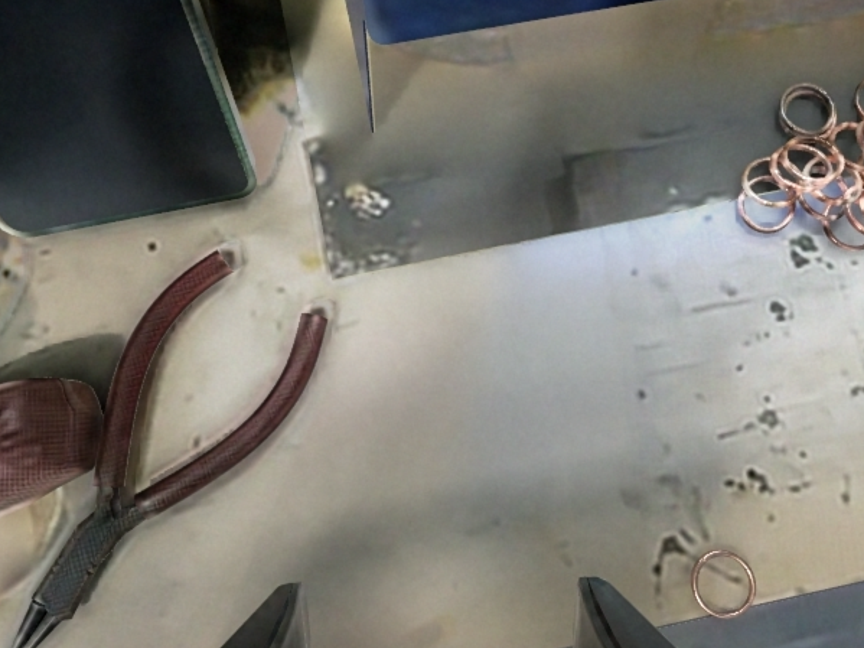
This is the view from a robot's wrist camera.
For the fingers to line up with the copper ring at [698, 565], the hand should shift eight centimetres right.
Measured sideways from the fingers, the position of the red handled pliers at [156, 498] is eight centimetres left.
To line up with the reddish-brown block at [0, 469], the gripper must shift left.
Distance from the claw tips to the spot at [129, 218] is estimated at nineteen centimetres.
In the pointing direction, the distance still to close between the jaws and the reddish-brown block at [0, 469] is ten centimetres.
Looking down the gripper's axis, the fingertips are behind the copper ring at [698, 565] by ten centimetres.
